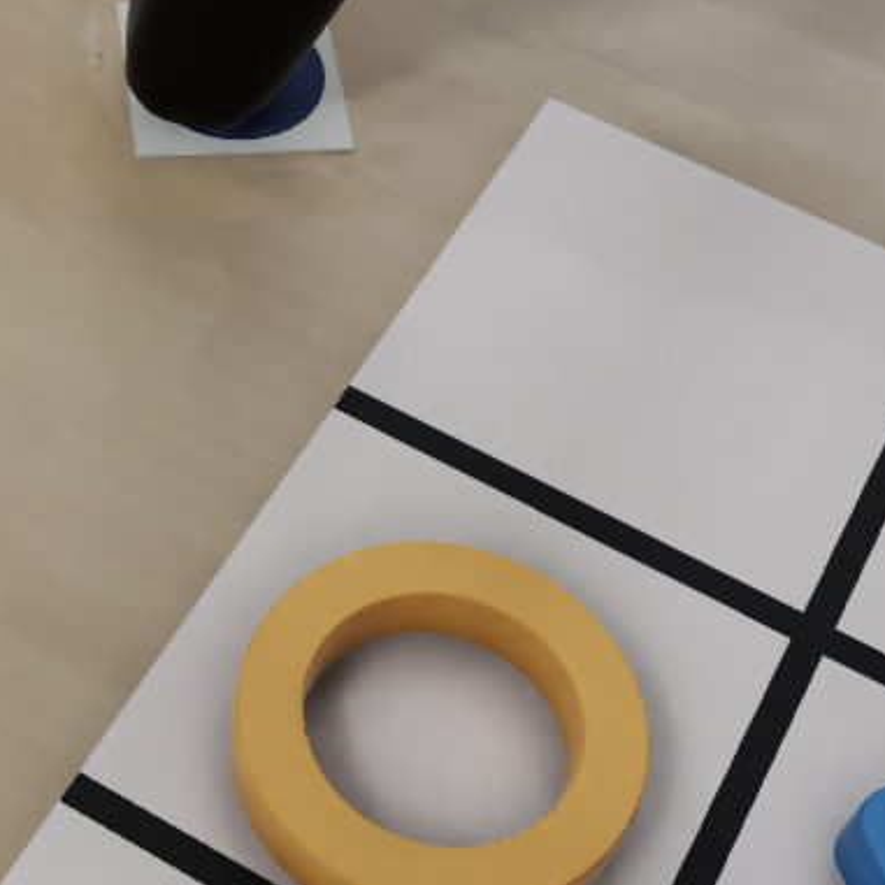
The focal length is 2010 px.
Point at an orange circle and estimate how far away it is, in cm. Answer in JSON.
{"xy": [298, 793], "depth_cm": 19.7}
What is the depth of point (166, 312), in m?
0.244
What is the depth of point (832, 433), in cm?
23.7
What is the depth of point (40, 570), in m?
0.222
